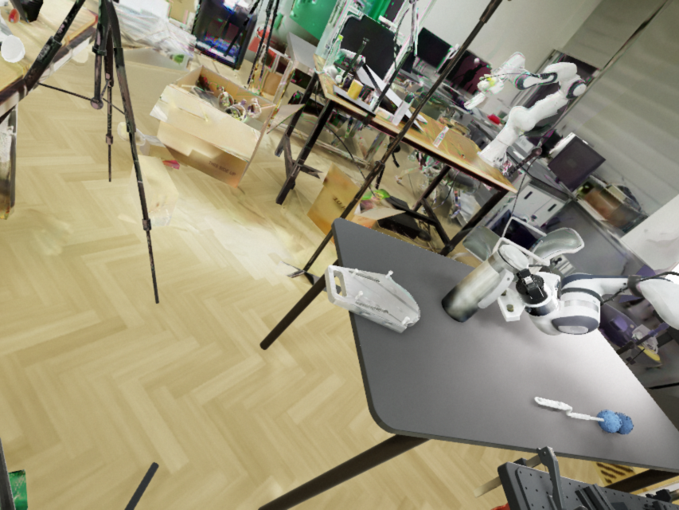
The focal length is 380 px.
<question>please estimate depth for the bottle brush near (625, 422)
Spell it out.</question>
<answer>One hundred eleven centimetres</answer>
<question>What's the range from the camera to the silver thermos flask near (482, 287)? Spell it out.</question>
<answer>One hundred eight centimetres</answer>
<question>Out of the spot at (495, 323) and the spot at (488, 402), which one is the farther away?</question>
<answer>The spot at (495, 323)</answer>
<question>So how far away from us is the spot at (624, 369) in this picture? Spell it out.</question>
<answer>One hundred fifty-two centimetres</answer>
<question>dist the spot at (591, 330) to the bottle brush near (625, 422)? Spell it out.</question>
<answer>Twenty-seven centimetres</answer>
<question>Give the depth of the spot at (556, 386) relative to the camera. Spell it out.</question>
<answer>One hundred seventeen centimetres</answer>
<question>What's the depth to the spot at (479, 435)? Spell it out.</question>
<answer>Eighty-five centimetres</answer>
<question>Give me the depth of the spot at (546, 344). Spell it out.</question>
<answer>One hundred thirty-four centimetres</answer>
